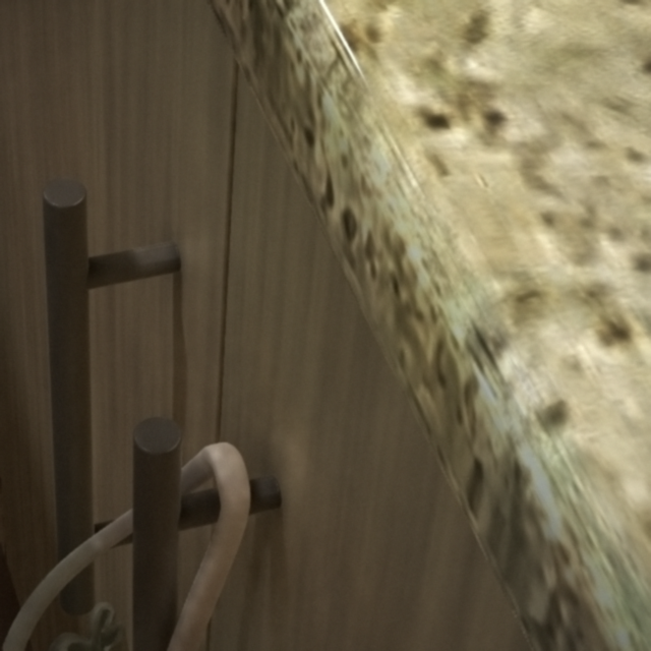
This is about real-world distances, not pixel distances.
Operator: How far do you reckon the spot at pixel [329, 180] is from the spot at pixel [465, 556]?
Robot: 96 millimetres
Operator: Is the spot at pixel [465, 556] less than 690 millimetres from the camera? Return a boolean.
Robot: true
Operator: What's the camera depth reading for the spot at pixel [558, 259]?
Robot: 282 millimetres
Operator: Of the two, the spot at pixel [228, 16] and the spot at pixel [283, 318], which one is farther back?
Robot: the spot at pixel [283, 318]
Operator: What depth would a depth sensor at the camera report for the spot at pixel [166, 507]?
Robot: 493 millimetres
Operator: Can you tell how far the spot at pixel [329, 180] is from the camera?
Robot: 320 millimetres
